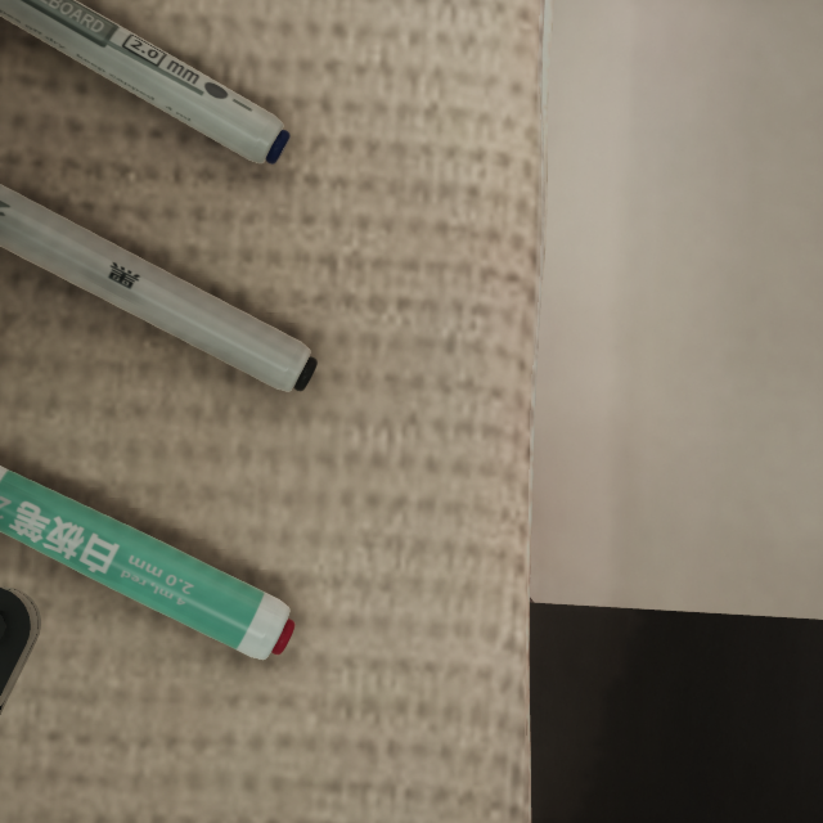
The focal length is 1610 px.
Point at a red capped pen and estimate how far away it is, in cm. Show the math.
Position in the image: (158, 571)
Edges: (124, 595), (152, 536)
Apparent size = √((152 − 124)² + (595 − 536)²) = 65 px
Real size ≈ 1.8 cm
Distance = focal length × real size ÷ apparent size = 1610 × 1.8 ÷ 65 = 44.6 cm
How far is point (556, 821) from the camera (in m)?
0.923
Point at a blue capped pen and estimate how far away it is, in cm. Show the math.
Position in the image: (79, 31)
Edges: (132, 92), (158, 47)
Apparent size = √((158 − 132)² + (92 − 47)²) = 52 px
Real size ≈ 1.5 cm
Distance = focal length × real size ÷ apparent size = 1610 × 1.5 ÷ 52 = 46.4 cm
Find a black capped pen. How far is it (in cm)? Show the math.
Position in the image: (117, 268)
Edges: (137, 316), (162, 268)
Apparent size = √((162 − 137)² + (316 − 268)²) = 54 px
Real size ≈ 1.5 cm
Distance = focal length × real size ÷ apparent size = 1610 × 1.5 ÷ 54 = 44.7 cm
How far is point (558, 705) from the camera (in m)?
0.953
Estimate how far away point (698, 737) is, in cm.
70.9
